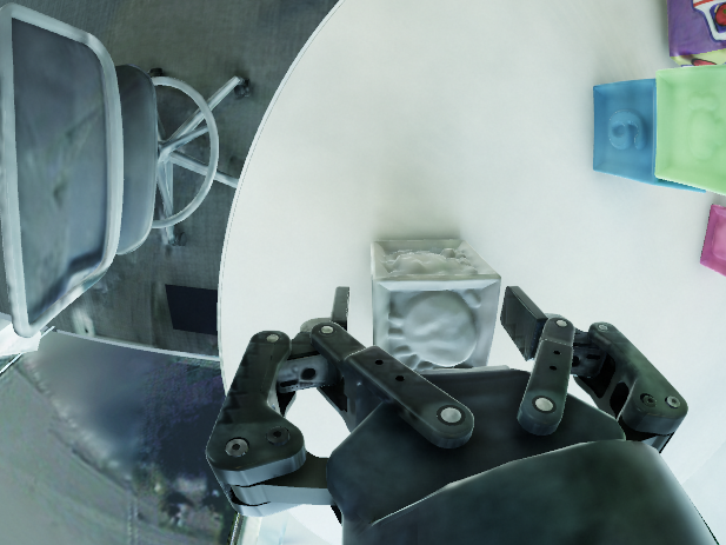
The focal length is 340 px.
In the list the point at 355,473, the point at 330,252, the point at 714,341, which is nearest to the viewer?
the point at 355,473

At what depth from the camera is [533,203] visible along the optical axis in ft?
0.581

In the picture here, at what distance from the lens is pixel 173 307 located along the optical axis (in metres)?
1.372

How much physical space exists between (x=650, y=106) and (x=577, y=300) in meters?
0.136

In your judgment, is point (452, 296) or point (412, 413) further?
point (452, 296)

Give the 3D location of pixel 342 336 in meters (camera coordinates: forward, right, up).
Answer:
(0.113, -0.007, -0.022)

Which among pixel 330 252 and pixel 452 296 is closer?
pixel 452 296

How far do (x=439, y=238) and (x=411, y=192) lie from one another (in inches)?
1.20

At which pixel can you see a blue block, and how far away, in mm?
(626,152), 138 mm

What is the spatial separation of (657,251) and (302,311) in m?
0.263

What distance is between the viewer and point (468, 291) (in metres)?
0.138

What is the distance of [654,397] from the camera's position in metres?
0.072

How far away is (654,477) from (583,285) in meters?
0.197

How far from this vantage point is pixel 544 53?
0.145 meters

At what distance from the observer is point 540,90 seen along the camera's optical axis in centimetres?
15.3

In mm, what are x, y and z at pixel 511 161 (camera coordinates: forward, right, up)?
(169, 82, 61)

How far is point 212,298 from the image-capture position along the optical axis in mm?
1357

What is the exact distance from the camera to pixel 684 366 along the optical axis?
0.235 metres

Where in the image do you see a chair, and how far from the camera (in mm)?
(74, 168), 342 mm
